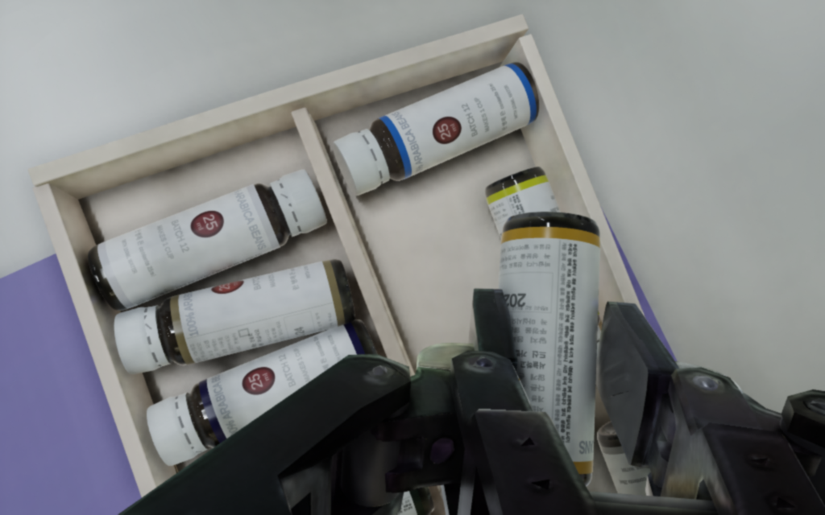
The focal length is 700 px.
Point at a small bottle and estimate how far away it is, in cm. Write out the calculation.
Pixel: (433, 132)
Endpoints: (382, 152), (535, 86)
Size in pixels = sqrt((535 - 382)^2 + (152 - 86)^2) = 167 px
True size: about 6.2 cm
Depth = focal length * true size / size in pixels = 700 * 6.2 / 167 = 26.0 cm
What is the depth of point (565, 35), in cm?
29.0
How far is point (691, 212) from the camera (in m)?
0.29
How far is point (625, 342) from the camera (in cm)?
14.8
